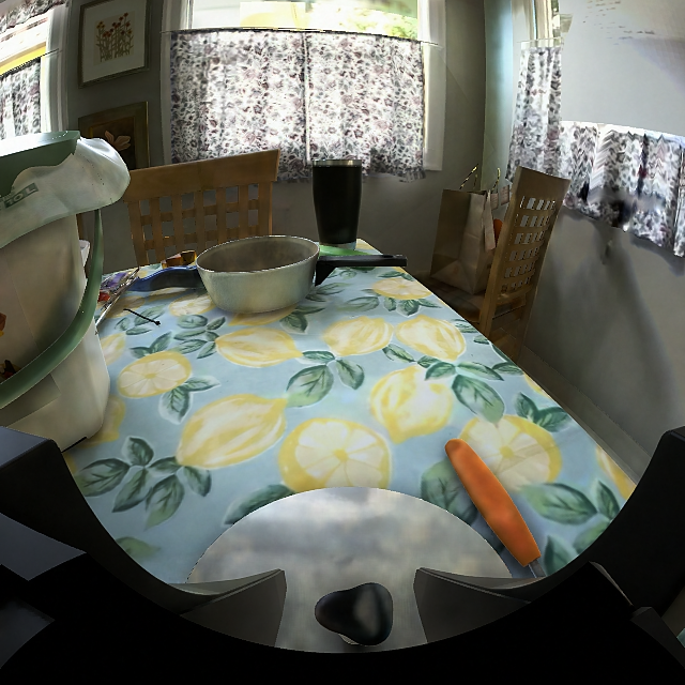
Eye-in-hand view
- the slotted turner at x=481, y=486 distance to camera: 17.5 cm
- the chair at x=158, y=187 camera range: 71.7 cm
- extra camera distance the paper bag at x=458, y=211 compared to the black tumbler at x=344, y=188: 64.3 cm
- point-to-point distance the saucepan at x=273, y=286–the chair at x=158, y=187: 62.4 cm
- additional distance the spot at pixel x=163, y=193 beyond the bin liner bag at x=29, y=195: 61.4 cm
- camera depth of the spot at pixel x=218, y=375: 28.4 cm
